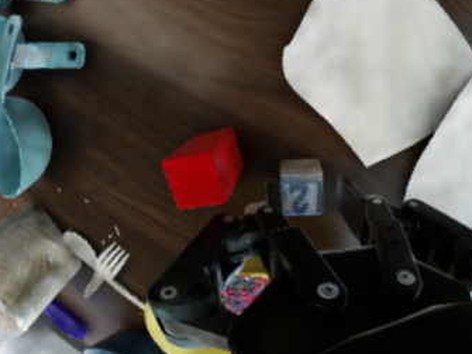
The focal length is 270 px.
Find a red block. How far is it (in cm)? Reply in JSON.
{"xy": [203, 177], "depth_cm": 13.6}
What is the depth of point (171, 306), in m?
0.070
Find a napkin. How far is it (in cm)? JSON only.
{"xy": [389, 71], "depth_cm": 15.7}
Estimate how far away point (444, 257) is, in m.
0.102
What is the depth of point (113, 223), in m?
0.230
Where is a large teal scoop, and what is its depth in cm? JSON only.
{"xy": [4, 124], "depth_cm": 19.0}
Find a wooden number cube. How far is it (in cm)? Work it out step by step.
Location: (299, 198)
Edges: (301, 159), (301, 215)
Span in pixels = 215 - 159 = 56 px
True span ≈ 3.7 cm
Depth = focal length * true span / span in pixels = 270 * 3.7 / 56 = 17.8 cm
